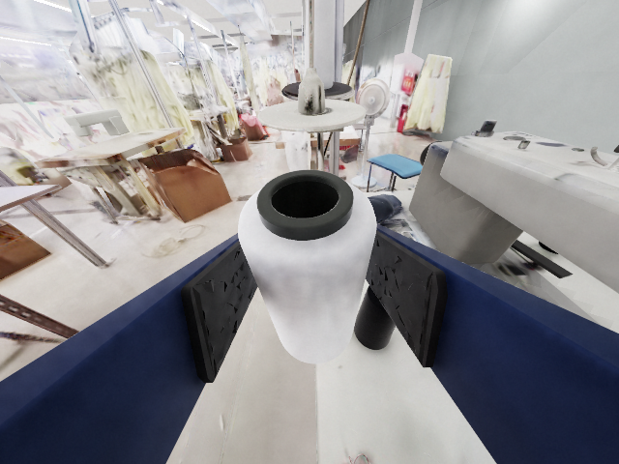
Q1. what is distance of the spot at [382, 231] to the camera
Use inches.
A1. 2.7 inches

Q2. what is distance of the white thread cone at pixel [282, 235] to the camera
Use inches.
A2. 1.9 inches

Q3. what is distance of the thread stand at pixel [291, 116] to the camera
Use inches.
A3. 8.0 inches

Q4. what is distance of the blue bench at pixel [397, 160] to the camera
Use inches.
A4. 68.1 inches

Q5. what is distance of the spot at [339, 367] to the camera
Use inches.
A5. 10.0 inches

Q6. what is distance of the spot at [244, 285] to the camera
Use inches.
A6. 2.6 inches

